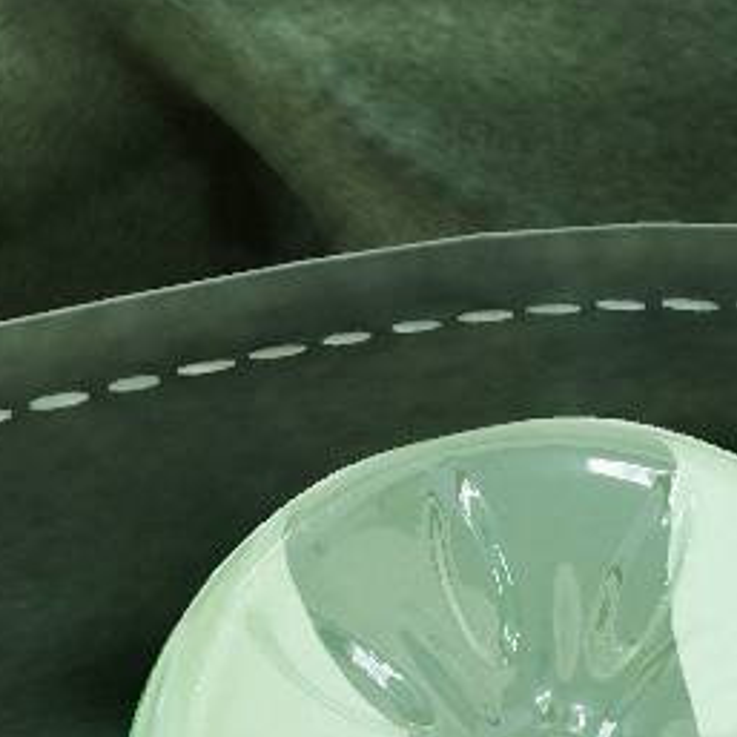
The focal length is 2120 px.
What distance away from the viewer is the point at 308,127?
0.369 metres

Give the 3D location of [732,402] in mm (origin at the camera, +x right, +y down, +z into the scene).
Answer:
(30, 3, 176)

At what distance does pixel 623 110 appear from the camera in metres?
0.328

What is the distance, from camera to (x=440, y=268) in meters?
0.160

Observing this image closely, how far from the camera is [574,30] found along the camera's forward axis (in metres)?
0.317

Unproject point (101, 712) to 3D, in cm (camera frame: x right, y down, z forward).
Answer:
(-2.4, 3.1, 19.7)

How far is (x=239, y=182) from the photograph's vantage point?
0.477 m

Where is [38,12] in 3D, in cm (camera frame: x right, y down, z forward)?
(-5.9, -6.4, 38.3)

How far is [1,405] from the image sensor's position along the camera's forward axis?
0.159 meters

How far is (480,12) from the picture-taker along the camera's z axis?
1.058 feet

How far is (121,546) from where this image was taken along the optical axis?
0.581ft

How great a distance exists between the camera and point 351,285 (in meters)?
0.159
